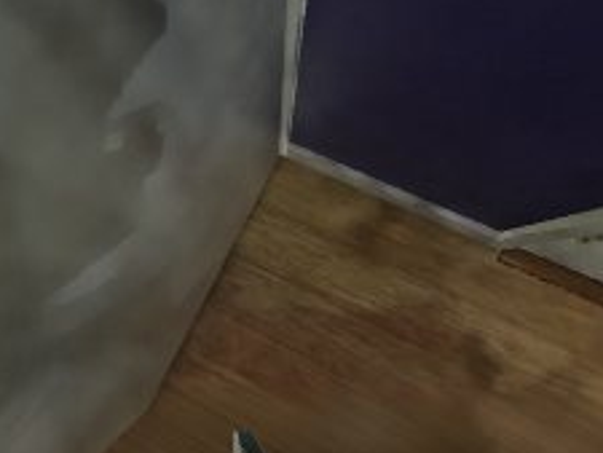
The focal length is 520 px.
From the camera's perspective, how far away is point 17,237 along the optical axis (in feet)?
0.79

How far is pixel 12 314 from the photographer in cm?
27.6

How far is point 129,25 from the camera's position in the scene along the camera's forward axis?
0.26m

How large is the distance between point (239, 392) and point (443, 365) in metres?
0.44

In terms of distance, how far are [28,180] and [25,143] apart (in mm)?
24

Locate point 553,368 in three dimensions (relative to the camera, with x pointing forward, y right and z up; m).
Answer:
(1.301, 0.457, -0.288)

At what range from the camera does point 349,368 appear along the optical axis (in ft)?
4.15

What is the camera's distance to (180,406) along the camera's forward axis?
48.15 inches

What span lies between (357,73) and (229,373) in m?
0.77

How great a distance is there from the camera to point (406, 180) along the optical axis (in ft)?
3.81

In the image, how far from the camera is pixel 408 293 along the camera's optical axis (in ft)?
4.25

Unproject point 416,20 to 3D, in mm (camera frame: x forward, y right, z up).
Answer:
(593, 97, 212)

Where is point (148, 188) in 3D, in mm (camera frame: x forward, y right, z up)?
(423, -135, 32)

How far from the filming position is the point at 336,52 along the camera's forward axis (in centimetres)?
72.2

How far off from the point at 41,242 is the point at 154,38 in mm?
139

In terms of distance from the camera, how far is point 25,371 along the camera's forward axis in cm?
33.8
